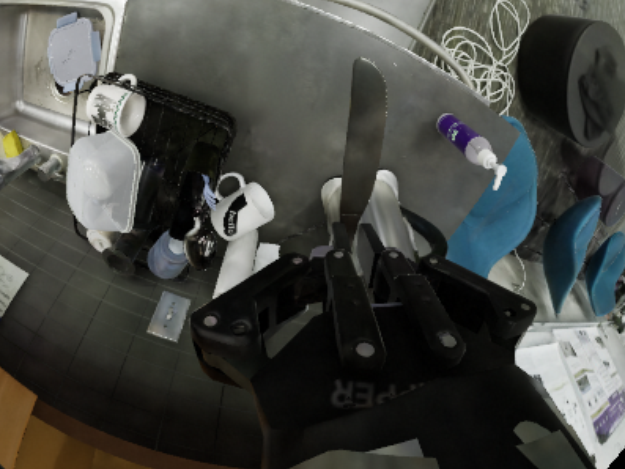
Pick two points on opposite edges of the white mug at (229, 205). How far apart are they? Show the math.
Actual span ≈ 12.6 cm
Endpoints: (211, 215), (264, 189)
Span in the image = √((264 − 211)² + (215 − 189)²) = 59 px
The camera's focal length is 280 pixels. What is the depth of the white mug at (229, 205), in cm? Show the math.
Depth = focal length × actual span ÷ span in the image = 280 × 12.6 ÷ 59 = 59.8 cm
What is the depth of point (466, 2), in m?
1.019
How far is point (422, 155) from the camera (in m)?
0.557
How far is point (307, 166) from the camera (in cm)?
57.4
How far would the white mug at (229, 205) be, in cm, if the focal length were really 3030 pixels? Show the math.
Depth = focal length × actual span ÷ span in the image = 3030 × 12.6 ÷ 59 = 647.1 cm
